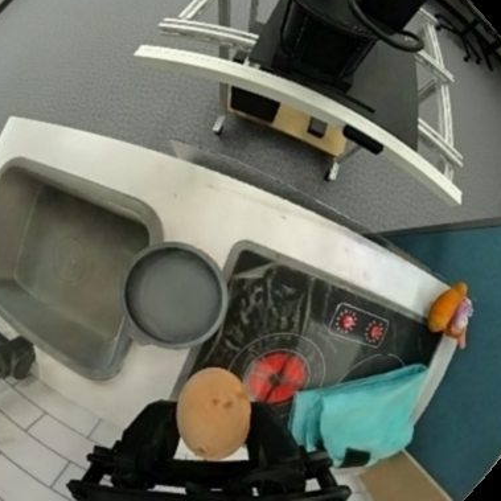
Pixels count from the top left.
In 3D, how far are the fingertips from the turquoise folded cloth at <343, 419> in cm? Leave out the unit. 15.7
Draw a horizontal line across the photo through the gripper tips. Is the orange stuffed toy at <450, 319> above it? yes
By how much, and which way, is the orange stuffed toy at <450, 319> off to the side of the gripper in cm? right 24.9
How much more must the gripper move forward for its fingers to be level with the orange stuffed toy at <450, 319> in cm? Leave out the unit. 5.7
